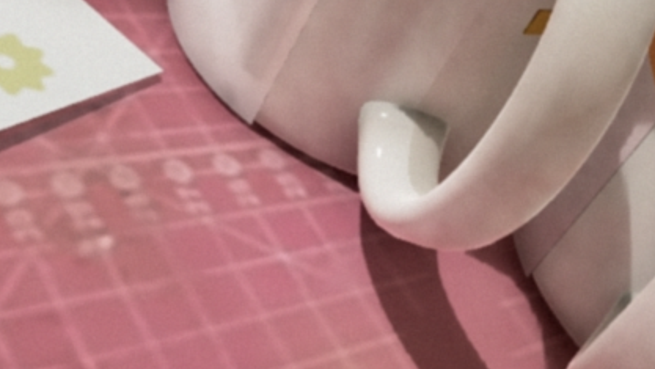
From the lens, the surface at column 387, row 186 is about 185 mm away.
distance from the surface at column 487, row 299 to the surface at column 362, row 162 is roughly 36 mm
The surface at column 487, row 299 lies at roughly 202 mm from the camera.
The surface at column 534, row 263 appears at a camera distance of 207 mm.
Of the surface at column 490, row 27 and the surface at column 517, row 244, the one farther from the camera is the surface at column 517, row 244.
